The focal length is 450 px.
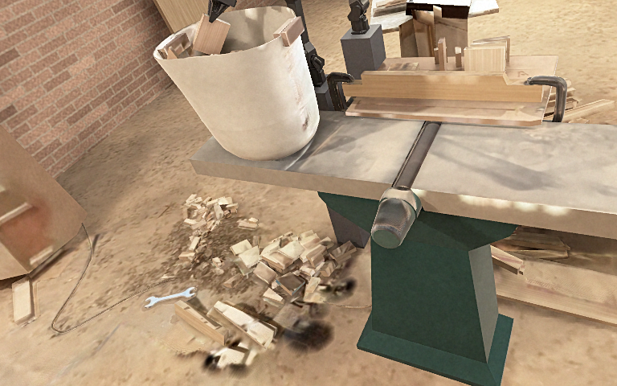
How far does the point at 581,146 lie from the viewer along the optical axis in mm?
1116

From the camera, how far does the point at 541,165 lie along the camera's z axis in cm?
110.1

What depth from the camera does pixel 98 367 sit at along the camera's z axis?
2011mm

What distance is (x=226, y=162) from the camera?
146.5 centimetres

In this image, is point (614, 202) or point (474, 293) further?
point (474, 293)

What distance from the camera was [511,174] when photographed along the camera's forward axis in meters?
1.104

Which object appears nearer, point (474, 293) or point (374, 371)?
point (474, 293)

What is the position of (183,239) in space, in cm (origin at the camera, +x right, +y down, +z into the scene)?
(-70.2, 26.0, 254.1)

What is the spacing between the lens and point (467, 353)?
1.553m

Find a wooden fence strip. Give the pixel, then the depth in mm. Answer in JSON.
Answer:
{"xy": [429, 89], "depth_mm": 1404}

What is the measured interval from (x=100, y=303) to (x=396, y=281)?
160.9 centimetres

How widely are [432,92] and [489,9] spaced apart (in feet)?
2.837

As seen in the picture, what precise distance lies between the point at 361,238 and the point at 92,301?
143.3cm

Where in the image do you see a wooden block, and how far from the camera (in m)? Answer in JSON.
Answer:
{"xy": [206, 42], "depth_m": 1.379}

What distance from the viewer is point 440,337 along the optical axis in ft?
5.160

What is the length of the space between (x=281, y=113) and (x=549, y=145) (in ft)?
2.325

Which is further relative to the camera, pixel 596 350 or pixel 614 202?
pixel 596 350

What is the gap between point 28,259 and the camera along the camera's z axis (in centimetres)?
243.5

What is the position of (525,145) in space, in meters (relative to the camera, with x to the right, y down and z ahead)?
(0.562, -0.124, 1.172)
